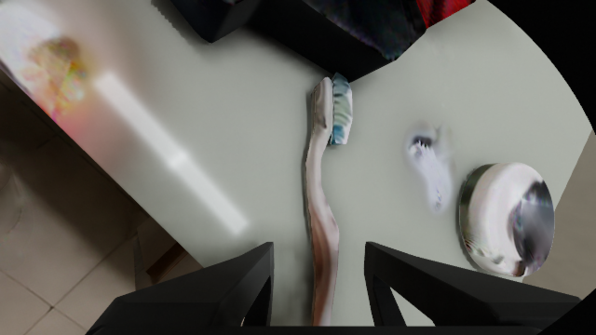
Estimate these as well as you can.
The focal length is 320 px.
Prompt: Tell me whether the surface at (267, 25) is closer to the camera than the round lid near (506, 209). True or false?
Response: true

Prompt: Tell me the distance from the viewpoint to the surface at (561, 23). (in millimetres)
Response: about 14 mm

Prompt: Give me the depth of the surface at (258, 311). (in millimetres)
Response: about 105 mm

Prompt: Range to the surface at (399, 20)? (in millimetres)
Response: about 133 mm

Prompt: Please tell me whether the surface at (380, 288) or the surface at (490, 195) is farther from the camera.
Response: the surface at (490, 195)

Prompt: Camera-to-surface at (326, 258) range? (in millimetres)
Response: about 143 mm

